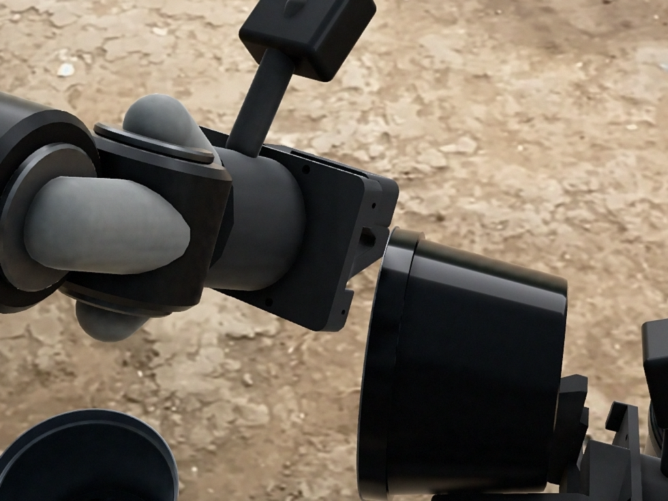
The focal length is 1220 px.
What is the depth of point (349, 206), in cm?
48.6
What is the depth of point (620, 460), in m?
0.635
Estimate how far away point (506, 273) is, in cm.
61.1
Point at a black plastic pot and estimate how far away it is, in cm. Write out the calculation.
Position in the image: (471, 364)
Opposite edges: (364, 361), (560, 384)
Span in pixels = sqrt((560 - 364)^2 + (384 - 361)^2) = 197 px
Actual span: about 9.4 cm
Distance = focal length * actual span / span in pixels = 1220 * 9.4 / 197 = 58.2 cm
